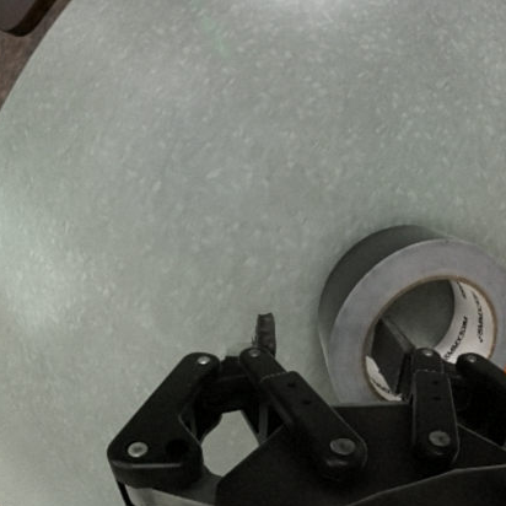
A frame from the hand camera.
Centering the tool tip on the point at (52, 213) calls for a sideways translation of 174 millimeters left.
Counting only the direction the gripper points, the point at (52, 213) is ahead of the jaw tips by 45 millimeters.
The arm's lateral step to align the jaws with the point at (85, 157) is 144 millimeters left.
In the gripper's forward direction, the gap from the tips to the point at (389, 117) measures 40 millimeters.
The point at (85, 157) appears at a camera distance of 184 millimeters.
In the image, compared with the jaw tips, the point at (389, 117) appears higher.
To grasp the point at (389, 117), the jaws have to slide right.
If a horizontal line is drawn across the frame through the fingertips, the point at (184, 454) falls below it.
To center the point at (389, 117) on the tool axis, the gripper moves 42 millimeters right and 117 millimeters up.
